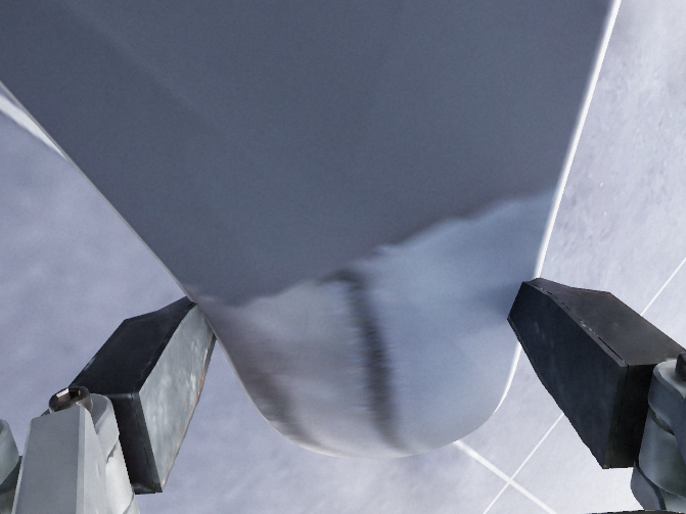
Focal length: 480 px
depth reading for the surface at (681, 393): 7 cm
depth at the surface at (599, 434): 8 cm
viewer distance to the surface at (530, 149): 8 cm
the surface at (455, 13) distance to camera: 6 cm
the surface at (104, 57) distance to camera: 6 cm
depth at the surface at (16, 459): 7 cm
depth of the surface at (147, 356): 8 cm
